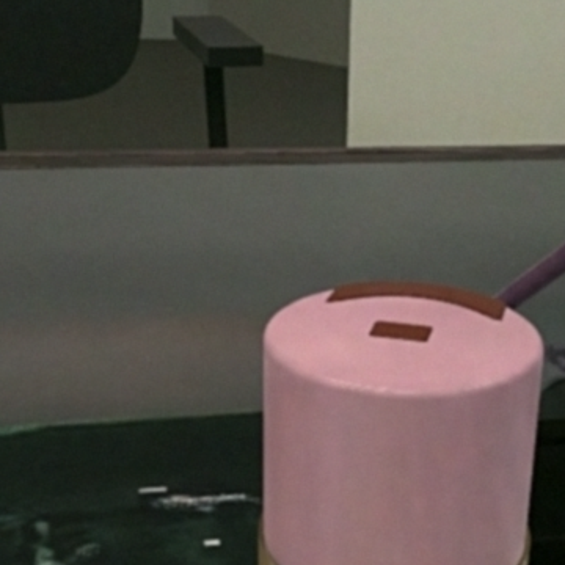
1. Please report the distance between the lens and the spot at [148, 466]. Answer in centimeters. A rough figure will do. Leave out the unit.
38
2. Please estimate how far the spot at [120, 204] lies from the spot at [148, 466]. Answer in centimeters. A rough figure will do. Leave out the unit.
30
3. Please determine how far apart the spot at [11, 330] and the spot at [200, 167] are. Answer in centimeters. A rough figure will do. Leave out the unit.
27
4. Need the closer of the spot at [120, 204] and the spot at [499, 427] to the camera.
spot at [499, 427]
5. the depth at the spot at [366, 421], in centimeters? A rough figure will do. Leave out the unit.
18
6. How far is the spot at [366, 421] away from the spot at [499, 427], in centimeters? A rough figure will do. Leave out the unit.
2
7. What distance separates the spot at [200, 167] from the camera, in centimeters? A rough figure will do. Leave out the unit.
74
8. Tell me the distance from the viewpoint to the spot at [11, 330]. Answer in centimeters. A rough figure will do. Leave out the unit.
50
